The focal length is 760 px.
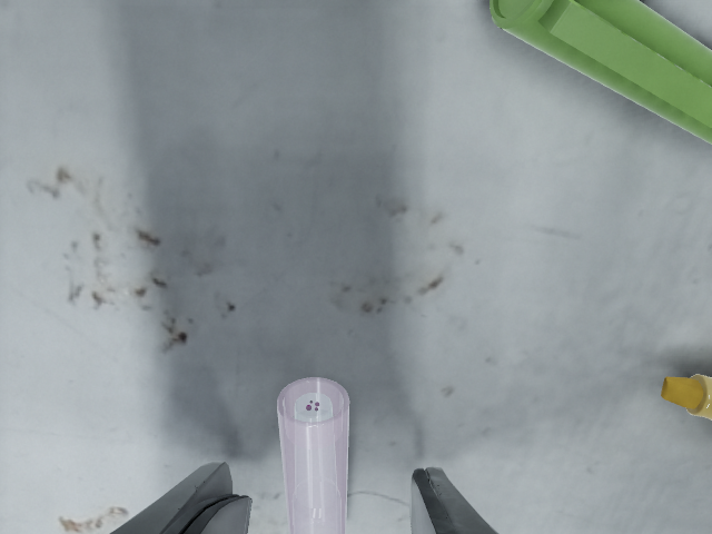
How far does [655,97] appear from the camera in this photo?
4.20 inches

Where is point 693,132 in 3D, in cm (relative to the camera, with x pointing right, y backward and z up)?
(5.0, -11.2, 2.0)

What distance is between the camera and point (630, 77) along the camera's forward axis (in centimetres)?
10.2

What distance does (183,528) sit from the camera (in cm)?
10.5

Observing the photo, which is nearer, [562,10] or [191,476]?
[562,10]

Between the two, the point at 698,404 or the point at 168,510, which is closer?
the point at 168,510

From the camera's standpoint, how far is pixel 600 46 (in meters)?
0.099

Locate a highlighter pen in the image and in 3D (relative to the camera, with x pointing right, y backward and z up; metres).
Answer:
[685, 393], at (0.059, -0.135, -0.022)

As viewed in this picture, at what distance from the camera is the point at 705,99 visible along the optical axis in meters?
0.104

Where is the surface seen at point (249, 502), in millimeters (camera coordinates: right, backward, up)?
(-21, -148, -46)

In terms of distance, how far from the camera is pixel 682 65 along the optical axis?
10.4 centimetres

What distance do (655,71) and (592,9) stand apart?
1.2 cm

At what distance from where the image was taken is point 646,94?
4.20 inches

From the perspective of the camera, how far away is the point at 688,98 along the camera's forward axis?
0.104 meters

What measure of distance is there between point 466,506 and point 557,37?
6.9 centimetres

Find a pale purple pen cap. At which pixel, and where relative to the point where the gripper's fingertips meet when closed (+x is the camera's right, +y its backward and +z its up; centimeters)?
[317, 429], offset (0.0, 0.6, 0.7)
